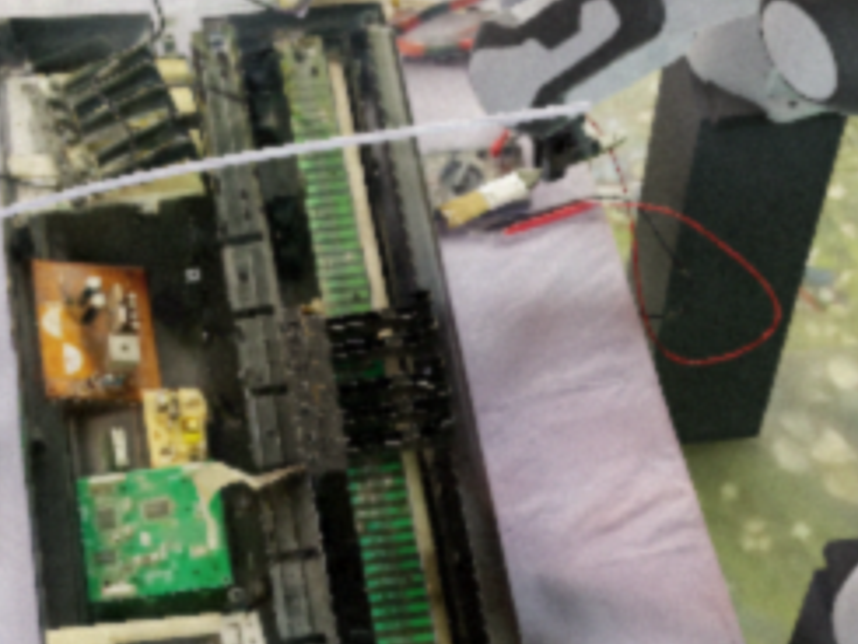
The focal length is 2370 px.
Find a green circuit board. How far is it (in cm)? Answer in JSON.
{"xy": [138, 519], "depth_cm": 199.6}
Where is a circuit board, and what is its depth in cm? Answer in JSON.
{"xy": [71, 309], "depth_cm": 209.2}
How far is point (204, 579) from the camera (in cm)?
196.3
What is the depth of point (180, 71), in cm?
220.1
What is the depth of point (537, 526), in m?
1.984
